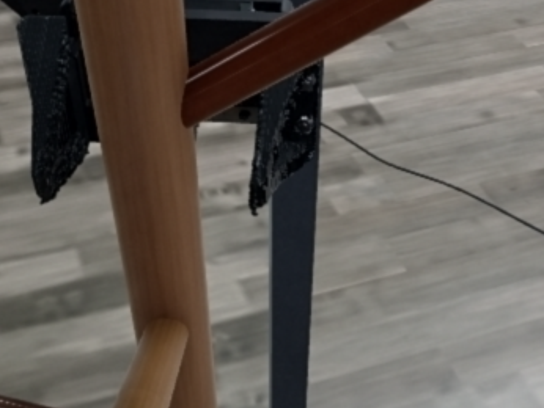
### Which sits in front relative to the camera, the point at (43, 298) or the point at (477, 190)?
the point at (43, 298)

### Is the point at (198, 319) nearer to the camera than the point at (483, 201), or the other way round?
the point at (198, 319)

### Could you estimate how far the point at (445, 96) is from the camera?
2.2 metres

### For this image, is the point at (203, 32) less than 0.6 metres away from the camera? Yes or no?
yes

### The point at (203, 32) is how far from the point at (477, 190)?
1.6 metres

### how far apart the point at (264, 330) and the point at (198, 319)
1.2 metres

### depth of the point at (264, 330)
1.6 metres

